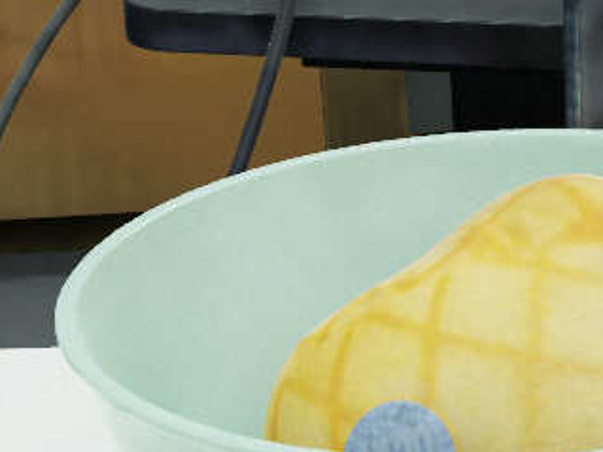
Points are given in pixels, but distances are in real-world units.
Going straight from pixel (299, 350) to pixel (222, 46) covers 35.1 cm.
The estimated depth of pixel (537, 409) from the camera is 52.1 cm.
Of pixel (276, 267) and pixel (469, 343), the shallower in depth is pixel (469, 343).
